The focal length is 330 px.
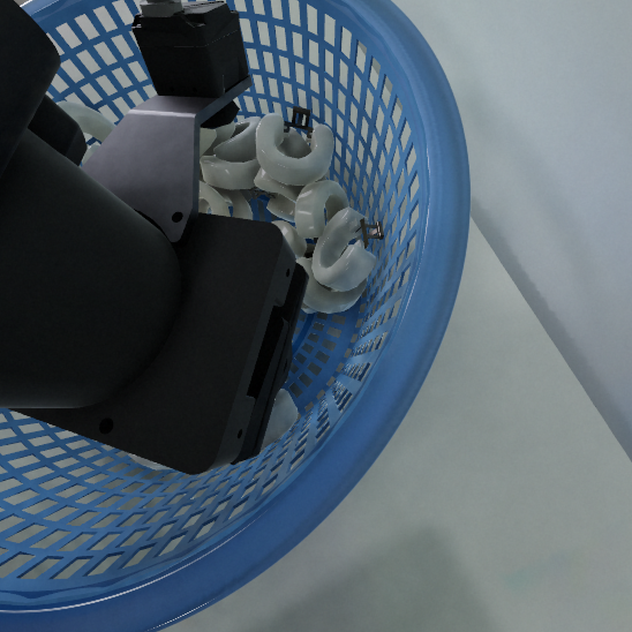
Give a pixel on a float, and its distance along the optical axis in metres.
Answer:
(328,246), 0.178 metres

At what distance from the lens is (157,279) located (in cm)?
8.1

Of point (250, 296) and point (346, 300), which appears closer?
point (250, 296)

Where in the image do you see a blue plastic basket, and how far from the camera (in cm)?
(238, 546), 8.3 cm

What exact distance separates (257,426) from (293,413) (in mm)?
61

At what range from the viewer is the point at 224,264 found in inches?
3.54

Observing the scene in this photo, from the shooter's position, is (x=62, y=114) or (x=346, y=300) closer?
(x=62, y=114)

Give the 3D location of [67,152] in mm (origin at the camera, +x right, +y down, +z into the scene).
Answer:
(-50, -33, 70)

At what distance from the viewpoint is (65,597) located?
0.089 m

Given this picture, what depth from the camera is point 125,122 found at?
0.108 metres

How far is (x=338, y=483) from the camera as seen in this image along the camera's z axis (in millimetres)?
82

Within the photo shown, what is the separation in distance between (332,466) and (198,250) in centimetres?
6.7

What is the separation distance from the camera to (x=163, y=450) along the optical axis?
0.260 ft

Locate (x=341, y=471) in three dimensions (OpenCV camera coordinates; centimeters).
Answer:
(0.7, 3.9, 8.3)

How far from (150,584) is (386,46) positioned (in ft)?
0.594

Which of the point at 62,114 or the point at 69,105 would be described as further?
the point at 69,105

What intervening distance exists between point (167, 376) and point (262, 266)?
3.6 cm

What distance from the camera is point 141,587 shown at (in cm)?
8.6

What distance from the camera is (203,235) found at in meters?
0.094
